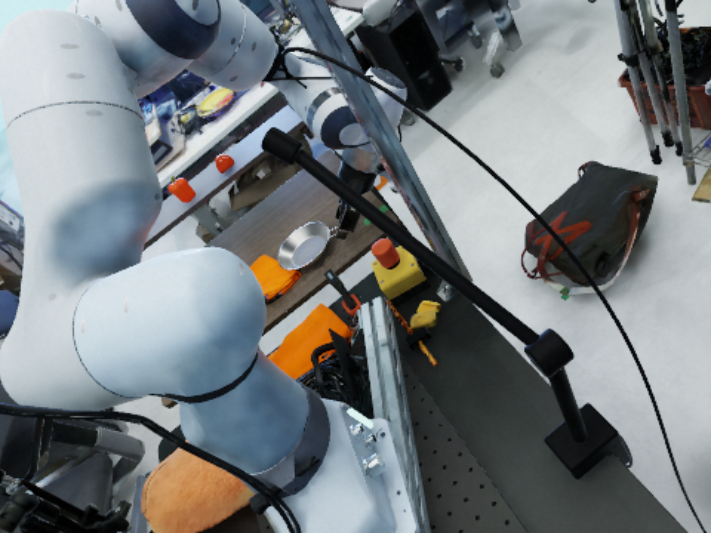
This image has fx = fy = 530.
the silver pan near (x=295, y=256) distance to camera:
1.23 metres
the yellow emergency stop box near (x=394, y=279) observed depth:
0.87 metres
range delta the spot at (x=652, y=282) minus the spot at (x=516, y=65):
-1.05 metres
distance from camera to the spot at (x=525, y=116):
2.27 metres
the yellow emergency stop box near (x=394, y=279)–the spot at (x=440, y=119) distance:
1.91 metres
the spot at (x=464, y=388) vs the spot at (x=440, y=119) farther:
The spot at (x=440, y=119)
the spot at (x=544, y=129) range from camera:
2.15 metres
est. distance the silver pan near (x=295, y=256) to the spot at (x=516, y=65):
1.87 metres
